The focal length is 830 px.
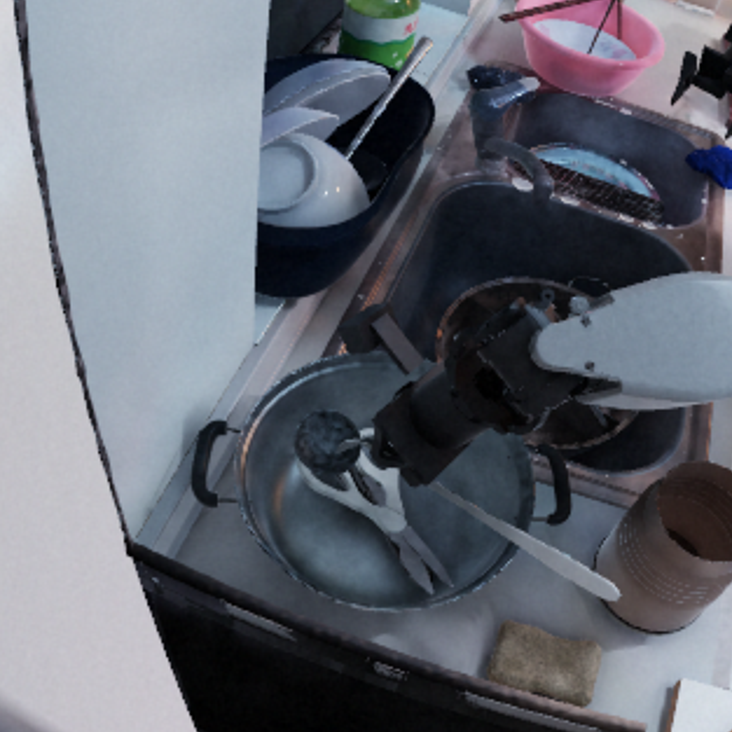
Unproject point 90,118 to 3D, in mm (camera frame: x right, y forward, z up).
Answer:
(-147, 403, 123)

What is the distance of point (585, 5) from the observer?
1.399m

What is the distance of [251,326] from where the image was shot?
0.831 metres

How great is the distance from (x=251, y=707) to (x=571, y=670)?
470 millimetres

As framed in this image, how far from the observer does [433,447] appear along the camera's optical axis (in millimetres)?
637

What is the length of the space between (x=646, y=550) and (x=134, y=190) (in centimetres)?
50.8

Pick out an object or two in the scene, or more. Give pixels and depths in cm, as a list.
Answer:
- pink plastic basin (560, 68): 128.2 cm

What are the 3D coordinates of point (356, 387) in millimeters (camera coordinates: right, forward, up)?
(-10, 845, -21)

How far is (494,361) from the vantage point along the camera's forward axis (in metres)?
0.551

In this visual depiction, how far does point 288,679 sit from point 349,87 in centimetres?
70.8

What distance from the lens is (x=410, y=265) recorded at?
105.7 centimetres

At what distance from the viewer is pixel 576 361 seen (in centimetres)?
51.5

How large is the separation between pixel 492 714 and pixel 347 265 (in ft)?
1.580

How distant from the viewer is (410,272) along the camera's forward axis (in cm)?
107.4

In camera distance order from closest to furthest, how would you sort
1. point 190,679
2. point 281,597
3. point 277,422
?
1. point 281,597
2. point 277,422
3. point 190,679

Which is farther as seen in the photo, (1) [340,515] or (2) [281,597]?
(1) [340,515]

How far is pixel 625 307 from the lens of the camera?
522 millimetres
